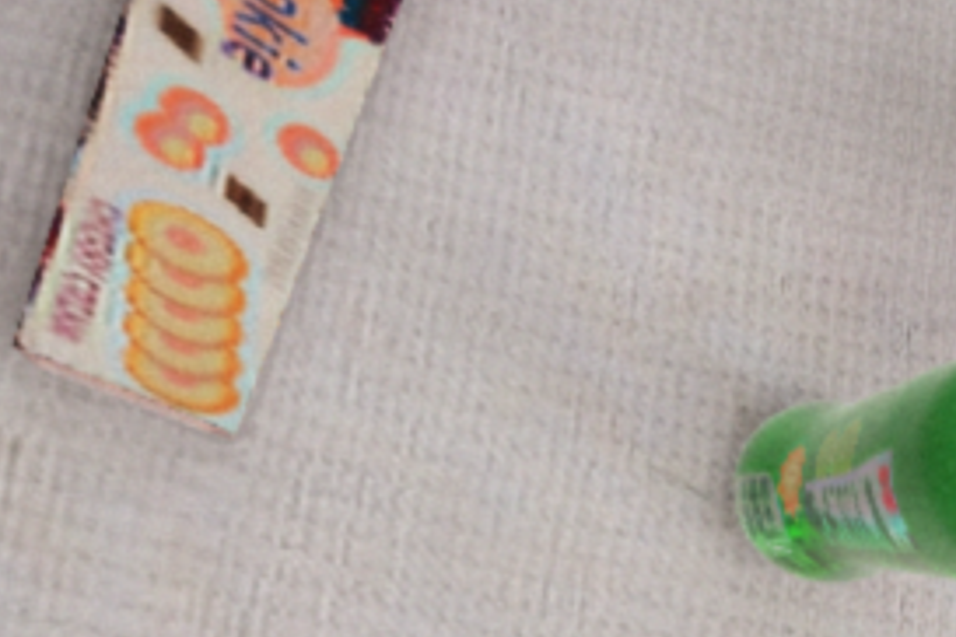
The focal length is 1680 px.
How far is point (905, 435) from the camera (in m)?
0.47
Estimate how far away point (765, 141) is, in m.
0.70
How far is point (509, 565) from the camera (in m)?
0.63
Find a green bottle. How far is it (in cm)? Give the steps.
Pixel: (908, 491)
Edge pixels: (896, 385), (952, 580)
Apparent size = sqrt((952 - 896)^2 + (580 - 385)^2) = 203 px
True size: about 5.7 cm
Depth = focal length * true size / apparent size = 1680 * 5.7 / 203 = 47.2 cm
